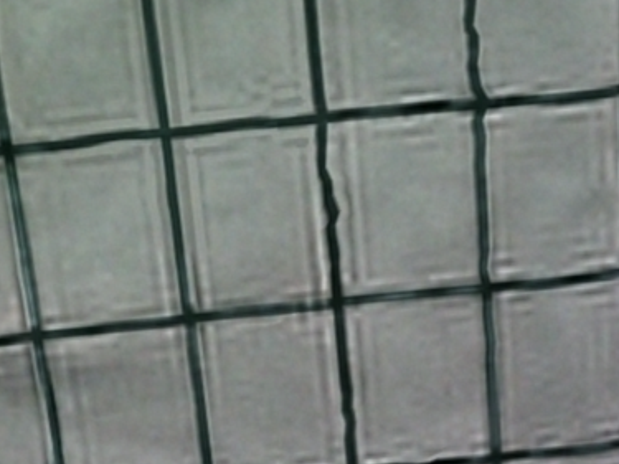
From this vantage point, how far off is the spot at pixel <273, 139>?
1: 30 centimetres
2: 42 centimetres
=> 1
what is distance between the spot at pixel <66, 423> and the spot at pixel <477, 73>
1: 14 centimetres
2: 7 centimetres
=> 1
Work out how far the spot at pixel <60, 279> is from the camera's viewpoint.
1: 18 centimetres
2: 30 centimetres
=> 2
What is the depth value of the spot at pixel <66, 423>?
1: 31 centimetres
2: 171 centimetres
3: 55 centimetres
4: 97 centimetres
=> 1
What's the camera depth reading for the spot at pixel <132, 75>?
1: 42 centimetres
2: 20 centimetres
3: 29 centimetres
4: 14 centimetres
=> 3
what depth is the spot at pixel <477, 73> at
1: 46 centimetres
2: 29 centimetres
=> 2
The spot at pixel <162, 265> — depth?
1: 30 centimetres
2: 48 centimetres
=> 1
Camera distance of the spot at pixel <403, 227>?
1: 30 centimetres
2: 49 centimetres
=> 1
